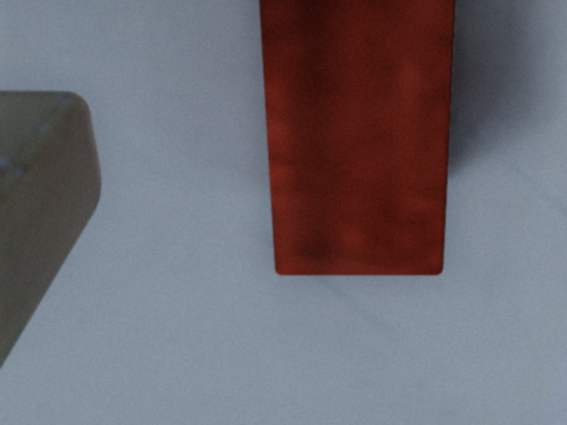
Input: How far are you from point <208, 391>? Measure from the fingertips. Tell me briefly.
Output: Right now, point <208, 391> is 0.099 m from the gripper tips.
Input: How far from the tips of my gripper is point <179, 162>? Use a full sentence.
Output: From the fingertips, the distance to point <179, 162> comes to 0.059 m.
Input: Estimate how much forward motion is left before the fingertips draw even with point <330, 253>. Use a full sentence.
Output: Counting only the direction the gripper points, point <330, 253> is ahead of the jaw tips by 0.011 m.
Input: Should the arm shift up or down, in the image from its camera, to be aimed at point <330, 253>? Use a full sentence.
Output: In this camera frame, the fingers aim at point <330, 253> once they move down.
